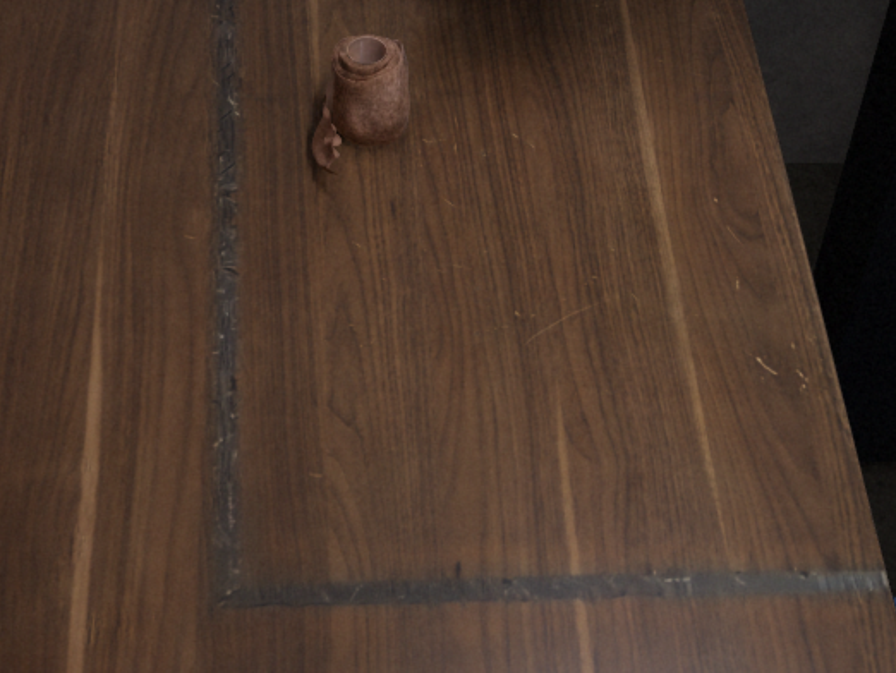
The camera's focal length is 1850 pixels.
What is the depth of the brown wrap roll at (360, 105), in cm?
157.0
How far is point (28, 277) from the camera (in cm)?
144.5
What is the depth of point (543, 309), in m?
1.444
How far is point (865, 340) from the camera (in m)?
2.227
